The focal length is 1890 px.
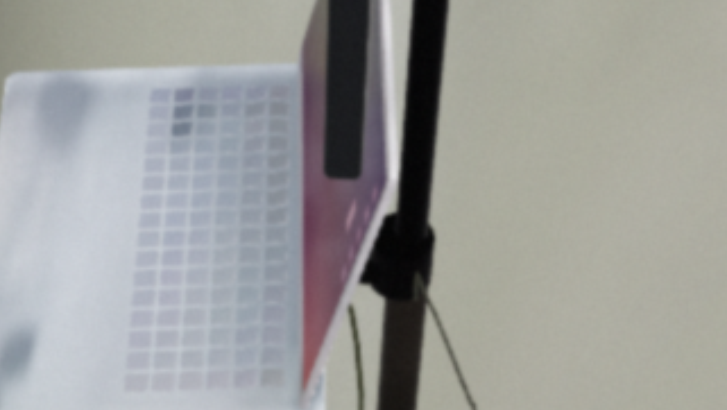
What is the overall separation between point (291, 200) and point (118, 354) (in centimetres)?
18.2

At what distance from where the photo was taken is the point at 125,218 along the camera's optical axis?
140.6 centimetres

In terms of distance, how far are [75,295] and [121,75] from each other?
0.735 ft

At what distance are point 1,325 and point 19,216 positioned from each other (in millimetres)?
102

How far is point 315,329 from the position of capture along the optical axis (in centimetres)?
125.8

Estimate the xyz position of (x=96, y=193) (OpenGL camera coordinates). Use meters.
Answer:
(-0.200, 0.008, -1.424)

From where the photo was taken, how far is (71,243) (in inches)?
54.79

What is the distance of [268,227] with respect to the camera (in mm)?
1394

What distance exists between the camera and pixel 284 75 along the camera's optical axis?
4.922 feet

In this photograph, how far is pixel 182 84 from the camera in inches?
58.96

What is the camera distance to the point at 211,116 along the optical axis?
1.473 metres

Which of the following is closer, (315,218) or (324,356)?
(324,356)

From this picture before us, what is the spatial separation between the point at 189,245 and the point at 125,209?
62 mm

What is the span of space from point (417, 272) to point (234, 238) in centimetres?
13.9

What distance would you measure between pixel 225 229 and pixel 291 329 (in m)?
0.107

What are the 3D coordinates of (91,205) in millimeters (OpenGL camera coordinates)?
(-203, 0, -1416)

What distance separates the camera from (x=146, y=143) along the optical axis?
1.456 meters

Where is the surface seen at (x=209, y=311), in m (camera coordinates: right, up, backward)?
(-0.109, -0.076, -1.344)

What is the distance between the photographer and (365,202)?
3.808ft
